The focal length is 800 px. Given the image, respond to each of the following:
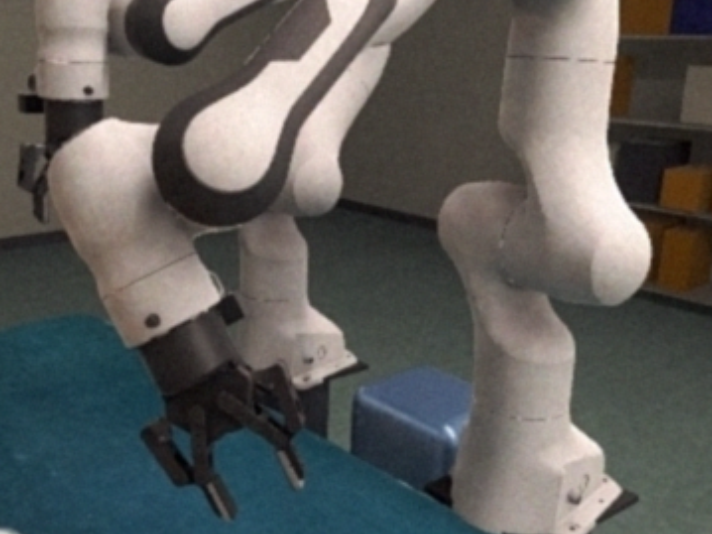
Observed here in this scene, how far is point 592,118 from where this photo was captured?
32.79 inches

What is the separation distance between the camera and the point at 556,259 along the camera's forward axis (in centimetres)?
82.7

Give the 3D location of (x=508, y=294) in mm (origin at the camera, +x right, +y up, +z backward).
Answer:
(171, -31, -923)

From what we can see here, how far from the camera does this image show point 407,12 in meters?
0.681

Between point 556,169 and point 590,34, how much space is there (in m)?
0.136

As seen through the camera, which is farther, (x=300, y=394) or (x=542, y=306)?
(x=300, y=394)

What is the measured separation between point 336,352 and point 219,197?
84.2 cm

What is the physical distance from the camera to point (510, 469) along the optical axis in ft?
3.043

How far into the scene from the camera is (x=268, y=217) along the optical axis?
1293 millimetres

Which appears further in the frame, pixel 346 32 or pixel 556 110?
pixel 556 110

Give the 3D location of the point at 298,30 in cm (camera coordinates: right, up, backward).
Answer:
(-4.3, 17.8, -59.9)

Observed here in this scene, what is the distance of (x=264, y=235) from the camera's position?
1271 mm

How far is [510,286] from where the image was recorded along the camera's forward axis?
3.021 ft

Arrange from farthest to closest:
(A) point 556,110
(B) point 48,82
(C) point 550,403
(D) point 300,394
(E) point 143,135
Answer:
(D) point 300,394, (B) point 48,82, (C) point 550,403, (A) point 556,110, (E) point 143,135

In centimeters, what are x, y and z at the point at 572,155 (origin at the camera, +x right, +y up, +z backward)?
(21.8, 11.3, -83.0)

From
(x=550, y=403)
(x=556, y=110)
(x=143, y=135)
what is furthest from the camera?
(x=550, y=403)

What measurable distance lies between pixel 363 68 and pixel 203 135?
76.1cm

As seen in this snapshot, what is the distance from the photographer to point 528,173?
844 mm

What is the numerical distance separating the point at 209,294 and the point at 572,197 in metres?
0.388

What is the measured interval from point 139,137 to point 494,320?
0.454 metres

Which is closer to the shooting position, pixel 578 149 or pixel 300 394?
pixel 578 149

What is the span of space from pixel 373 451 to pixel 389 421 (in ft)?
0.222

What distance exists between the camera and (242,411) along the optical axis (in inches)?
26.07
